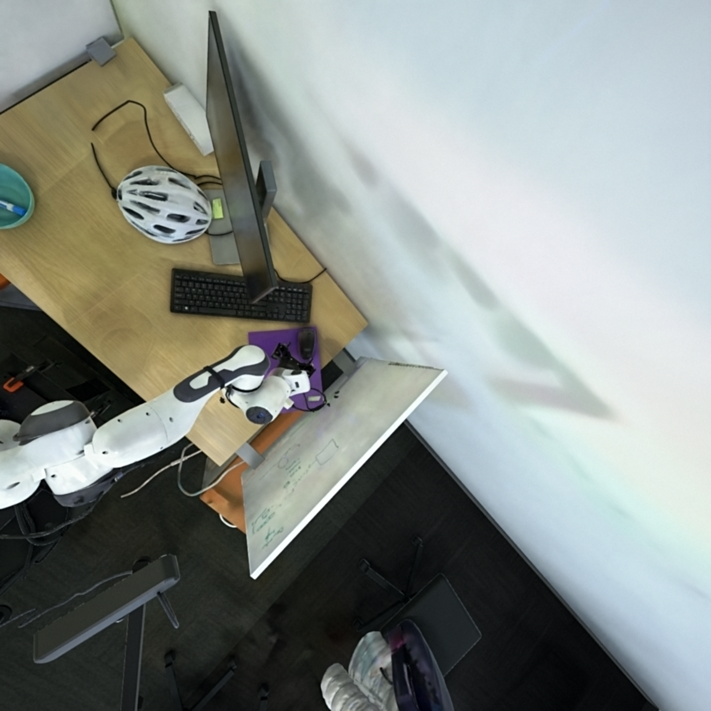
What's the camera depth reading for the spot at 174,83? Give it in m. approx. 1.110 meters
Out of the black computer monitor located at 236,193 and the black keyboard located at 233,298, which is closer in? the black computer monitor
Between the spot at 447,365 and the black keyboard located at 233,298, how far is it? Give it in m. approx. 0.731 meters
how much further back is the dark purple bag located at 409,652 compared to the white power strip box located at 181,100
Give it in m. approx. 0.588 meters
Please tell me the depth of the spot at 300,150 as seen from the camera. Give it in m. approx. 0.846 meters
